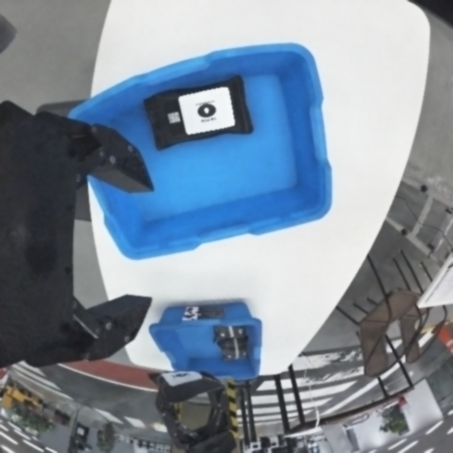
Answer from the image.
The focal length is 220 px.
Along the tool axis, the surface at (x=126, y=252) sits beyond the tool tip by 106 mm.
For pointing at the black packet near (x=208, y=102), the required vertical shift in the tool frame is up.
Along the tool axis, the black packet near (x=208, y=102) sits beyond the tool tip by 43 mm.
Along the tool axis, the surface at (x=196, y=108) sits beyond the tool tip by 47 mm.
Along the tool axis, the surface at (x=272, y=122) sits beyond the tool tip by 102 mm.
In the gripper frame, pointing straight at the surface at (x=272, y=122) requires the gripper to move up.
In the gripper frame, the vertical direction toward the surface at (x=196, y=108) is up.
